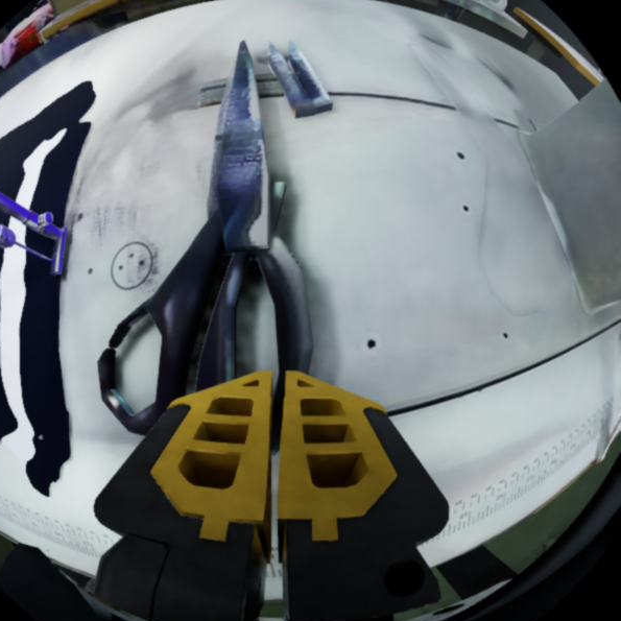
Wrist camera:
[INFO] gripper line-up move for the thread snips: 1.9 cm right / 10.9 cm up
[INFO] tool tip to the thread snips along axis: 10.5 cm
